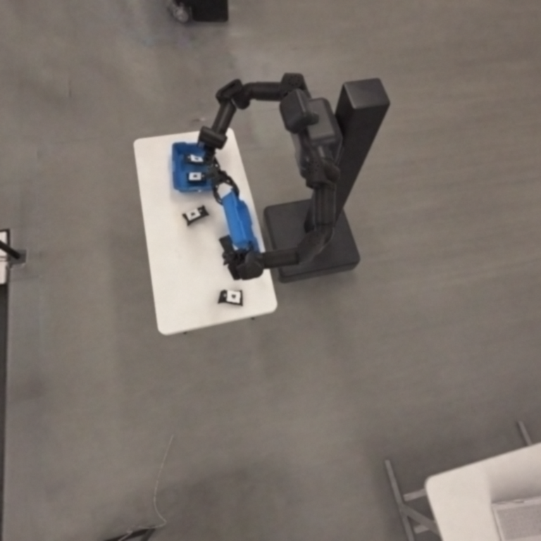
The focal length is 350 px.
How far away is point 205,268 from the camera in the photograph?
184.0 cm

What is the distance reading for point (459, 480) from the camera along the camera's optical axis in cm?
158.1

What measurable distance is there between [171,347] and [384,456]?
1564 millimetres

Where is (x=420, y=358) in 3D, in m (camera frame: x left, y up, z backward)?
(-1.069, -0.626, -2.520)

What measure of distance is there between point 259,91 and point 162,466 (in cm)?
218.2

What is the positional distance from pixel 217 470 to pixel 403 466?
117.9 centimetres

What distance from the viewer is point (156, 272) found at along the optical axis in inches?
71.37

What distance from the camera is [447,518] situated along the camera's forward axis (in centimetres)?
152.3

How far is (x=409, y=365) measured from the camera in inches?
98.20

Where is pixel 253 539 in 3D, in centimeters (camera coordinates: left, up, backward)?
(10.0, -156.4, -205.4)

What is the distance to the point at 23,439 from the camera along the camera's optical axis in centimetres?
214.7

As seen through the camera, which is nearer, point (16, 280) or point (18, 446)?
point (18, 446)

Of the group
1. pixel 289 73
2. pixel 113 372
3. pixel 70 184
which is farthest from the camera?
pixel 70 184

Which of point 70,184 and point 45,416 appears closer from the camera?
point 45,416

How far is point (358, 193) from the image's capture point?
299.7 centimetres

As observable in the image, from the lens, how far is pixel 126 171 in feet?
9.51

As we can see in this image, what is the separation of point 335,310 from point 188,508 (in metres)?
1.56
